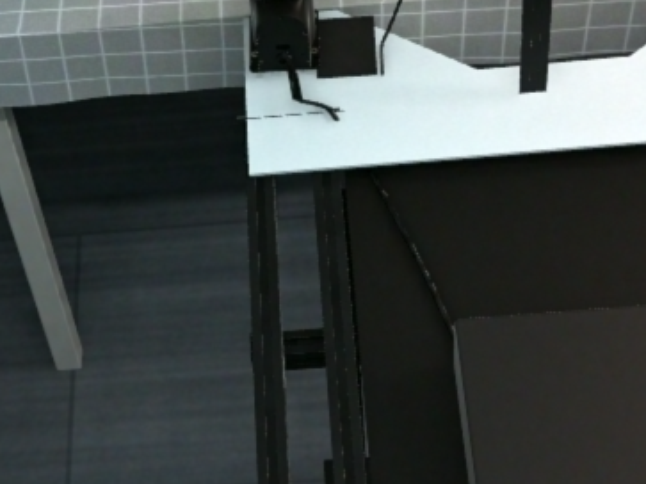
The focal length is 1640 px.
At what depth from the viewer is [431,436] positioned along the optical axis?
1589 millimetres

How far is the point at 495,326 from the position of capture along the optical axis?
158.2cm

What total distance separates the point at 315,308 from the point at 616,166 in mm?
872

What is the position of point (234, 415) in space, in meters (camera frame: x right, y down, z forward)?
(-0.134, 0.262, 2.460)

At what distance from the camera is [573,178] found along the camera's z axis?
1.782m

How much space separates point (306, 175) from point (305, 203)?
6.2cm

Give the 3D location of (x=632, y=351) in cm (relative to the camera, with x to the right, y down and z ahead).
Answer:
(28.9, 10.3, 155.7)

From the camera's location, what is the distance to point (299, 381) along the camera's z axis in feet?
8.177

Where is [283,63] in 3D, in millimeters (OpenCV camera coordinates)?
(-44, -200, 1845)

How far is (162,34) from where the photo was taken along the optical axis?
1.932 metres

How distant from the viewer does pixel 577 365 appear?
1.549 m

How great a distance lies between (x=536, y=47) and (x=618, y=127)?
0.123 metres

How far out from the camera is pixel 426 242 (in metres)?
1.738

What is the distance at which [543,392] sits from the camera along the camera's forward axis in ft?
5.029

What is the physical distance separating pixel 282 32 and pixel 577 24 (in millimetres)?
374

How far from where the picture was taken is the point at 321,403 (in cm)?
246.7

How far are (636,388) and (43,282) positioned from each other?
3.519 ft

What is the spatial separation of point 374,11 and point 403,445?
577 mm
